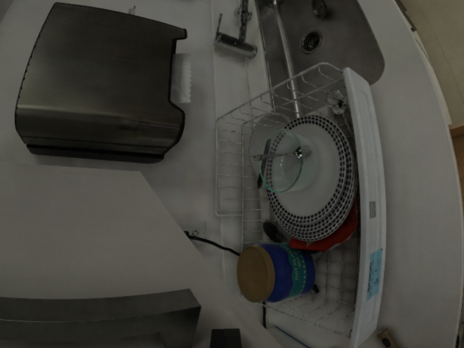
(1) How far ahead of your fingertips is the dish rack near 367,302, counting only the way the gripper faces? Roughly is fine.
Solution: The gripper's remaining advance to be level with the dish rack near 367,302 is 31 cm.
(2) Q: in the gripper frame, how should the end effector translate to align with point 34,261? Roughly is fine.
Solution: Lining the jaws up with point 34,261 requires a translation of 12 cm left and 2 cm up.
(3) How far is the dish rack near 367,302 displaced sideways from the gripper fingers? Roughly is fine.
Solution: To line the gripper up with the dish rack near 367,302, it needs to move 27 cm right.
